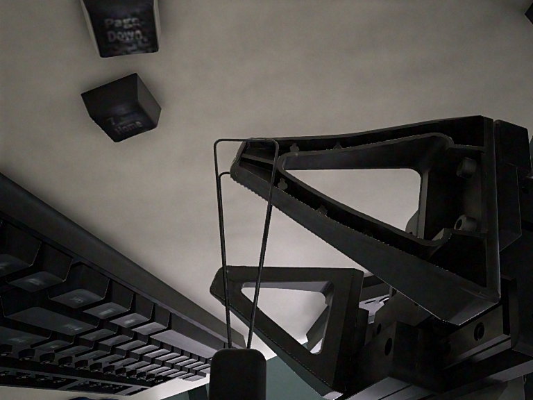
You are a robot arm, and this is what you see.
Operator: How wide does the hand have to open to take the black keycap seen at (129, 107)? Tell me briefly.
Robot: Roughly 1.9 cm.
